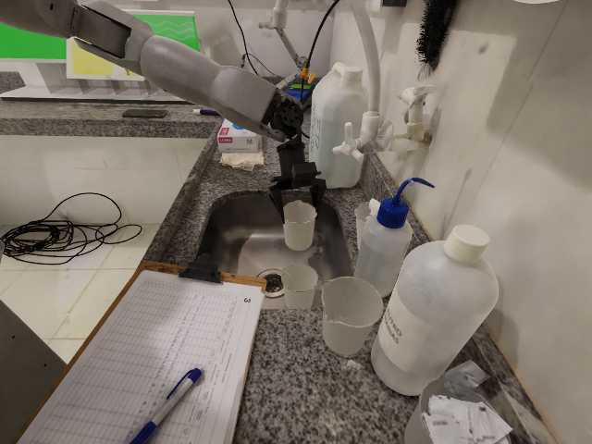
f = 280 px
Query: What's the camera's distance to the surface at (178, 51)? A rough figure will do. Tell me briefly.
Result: Close to 56 cm.
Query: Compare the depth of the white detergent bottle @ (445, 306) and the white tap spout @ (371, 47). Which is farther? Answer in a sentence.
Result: The white tap spout is the more distant one.
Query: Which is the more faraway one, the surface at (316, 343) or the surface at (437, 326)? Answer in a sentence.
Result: I'd go with the surface at (316, 343).
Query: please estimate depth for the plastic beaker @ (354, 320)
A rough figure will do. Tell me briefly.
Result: Maybe 44 cm.
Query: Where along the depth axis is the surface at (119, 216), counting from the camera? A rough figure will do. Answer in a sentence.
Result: I'd estimate 197 cm.
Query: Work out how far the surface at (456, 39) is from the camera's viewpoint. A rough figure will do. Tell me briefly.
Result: Roughly 40 cm from the viewpoint.
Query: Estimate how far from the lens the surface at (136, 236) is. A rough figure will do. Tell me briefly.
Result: Roughly 191 cm from the viewpoint.
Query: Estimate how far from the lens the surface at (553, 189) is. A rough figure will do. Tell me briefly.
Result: Somewhere near 25 cm.
